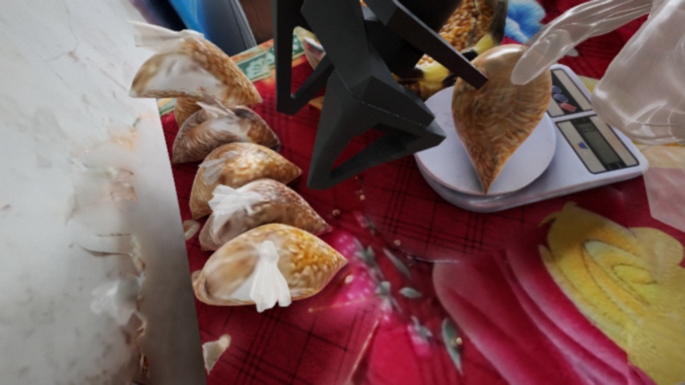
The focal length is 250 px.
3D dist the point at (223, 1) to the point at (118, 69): 75 cm.
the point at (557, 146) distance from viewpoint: 27 cm.
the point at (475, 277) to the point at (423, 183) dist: 11 cm.
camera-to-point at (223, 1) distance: 102 cm.
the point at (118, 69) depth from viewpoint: 49 cm.
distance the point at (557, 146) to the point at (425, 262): 19 cm.
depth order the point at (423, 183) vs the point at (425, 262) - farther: The point at (423, 183).
